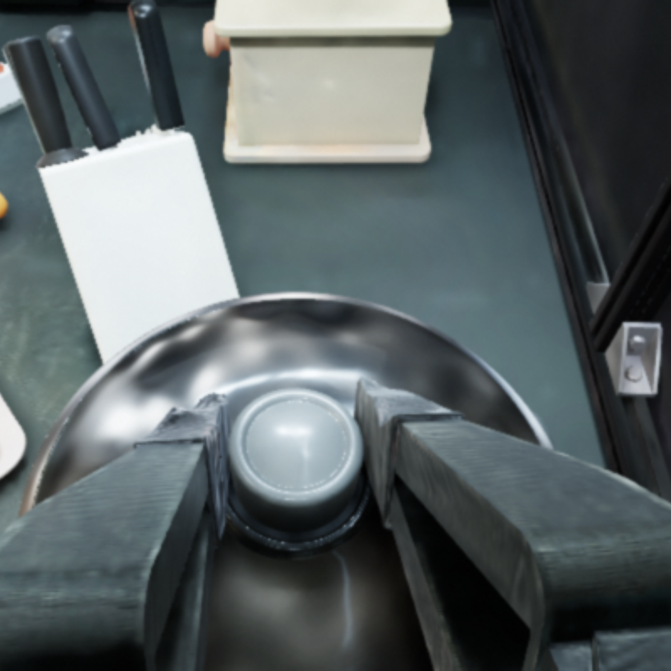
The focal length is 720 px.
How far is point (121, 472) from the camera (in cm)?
10.4
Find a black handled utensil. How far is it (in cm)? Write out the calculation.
Location: (42, 99)
Endpoints: (32, 37), (63, 164)
Apparent size = sqrt((63 - 32)**2 + (164 - 37)**2) = 131 px
Physical size ~ 5.4 cm
Depth = focal length * physical size / apparent size = 720 * 5.4 / 131 = 29.7 cm
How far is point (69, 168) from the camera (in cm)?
31.6
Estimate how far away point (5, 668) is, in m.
0.070
